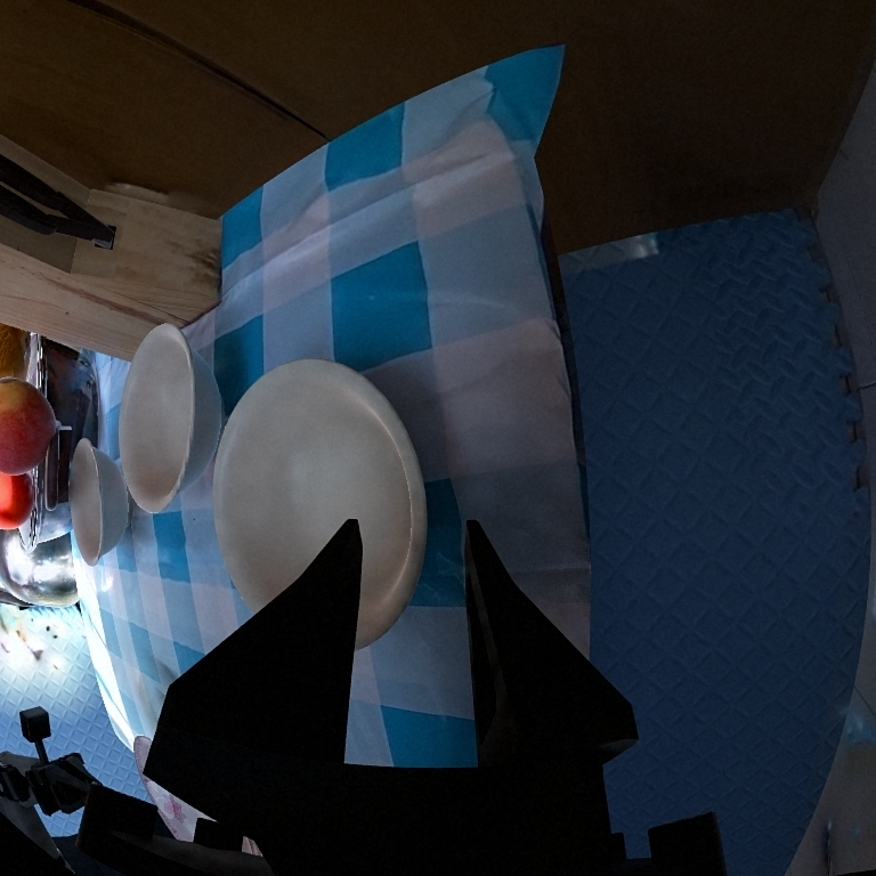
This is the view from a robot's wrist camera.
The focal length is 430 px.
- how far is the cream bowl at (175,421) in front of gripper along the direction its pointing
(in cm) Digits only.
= 13.3
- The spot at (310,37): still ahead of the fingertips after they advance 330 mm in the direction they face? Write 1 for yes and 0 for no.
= 0
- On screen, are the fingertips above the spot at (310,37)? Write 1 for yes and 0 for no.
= 0
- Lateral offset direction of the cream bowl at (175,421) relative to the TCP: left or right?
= left
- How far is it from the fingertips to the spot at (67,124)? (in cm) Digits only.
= 29.0
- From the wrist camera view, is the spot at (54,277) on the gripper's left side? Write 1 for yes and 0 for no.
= 1
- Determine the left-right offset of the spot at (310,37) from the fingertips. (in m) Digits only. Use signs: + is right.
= -0.053
